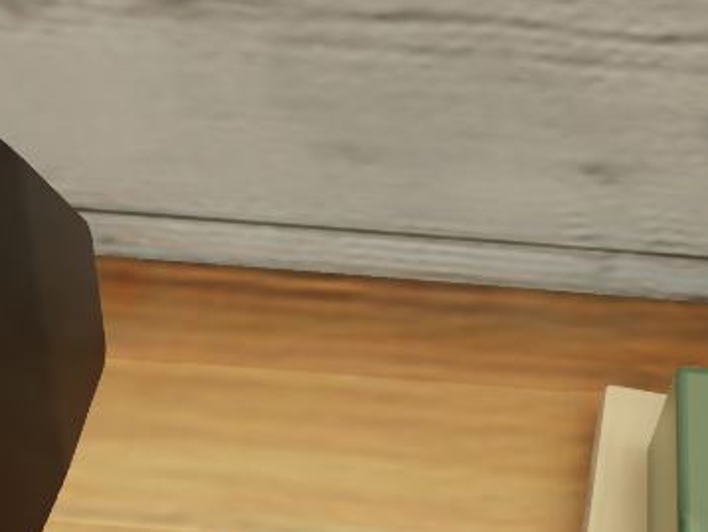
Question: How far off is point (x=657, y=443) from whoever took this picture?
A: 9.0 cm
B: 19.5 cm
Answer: B: 19.5 cm

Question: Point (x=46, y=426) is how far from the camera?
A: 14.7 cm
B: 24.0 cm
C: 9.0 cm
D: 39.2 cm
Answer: C: 9.0 cm

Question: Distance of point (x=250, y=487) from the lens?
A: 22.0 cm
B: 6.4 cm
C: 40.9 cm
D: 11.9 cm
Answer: A: 22.0 cm

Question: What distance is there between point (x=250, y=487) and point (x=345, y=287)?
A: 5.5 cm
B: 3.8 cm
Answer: B: 3.8 cm

